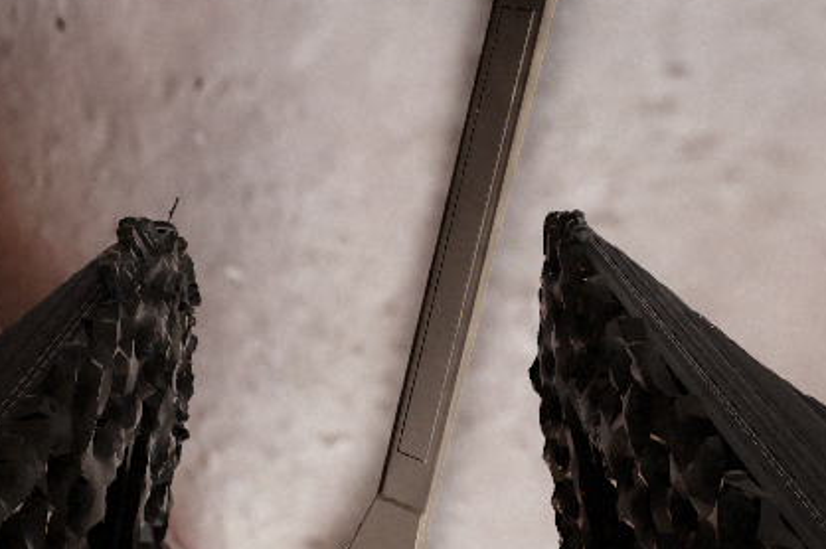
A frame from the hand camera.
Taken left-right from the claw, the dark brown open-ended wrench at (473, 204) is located 2.0 cm right.
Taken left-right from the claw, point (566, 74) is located 3.7 cm right.
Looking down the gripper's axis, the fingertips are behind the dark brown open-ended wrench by 6.0 cm.
